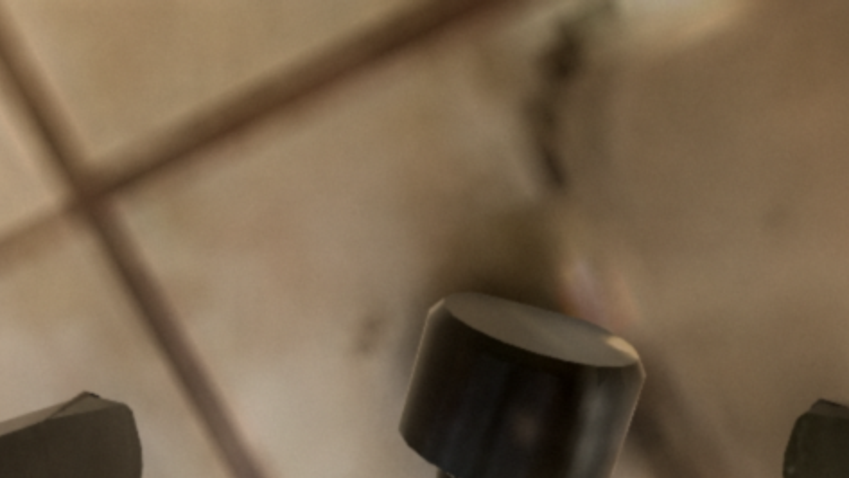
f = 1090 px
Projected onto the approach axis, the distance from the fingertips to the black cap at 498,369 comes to 1.4 centimetres.
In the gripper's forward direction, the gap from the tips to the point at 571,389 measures 1.2 centimetres.
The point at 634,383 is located 3.4 centimetres from the end effector's fingertips.
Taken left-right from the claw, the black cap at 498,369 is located 0.6 centimetres right.
